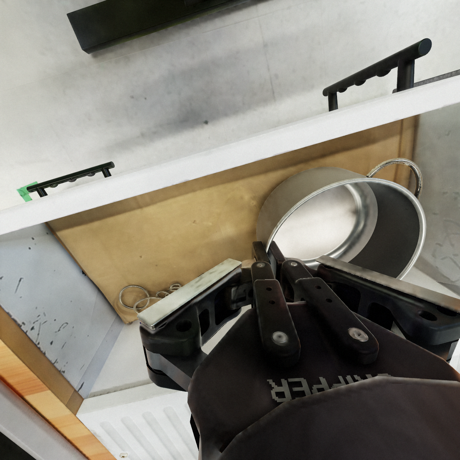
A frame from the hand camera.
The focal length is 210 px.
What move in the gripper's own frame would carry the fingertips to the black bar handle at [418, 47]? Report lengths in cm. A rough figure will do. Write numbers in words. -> right by sixteen centimetres, up by seventeen centimetres and forward by ten centimetres
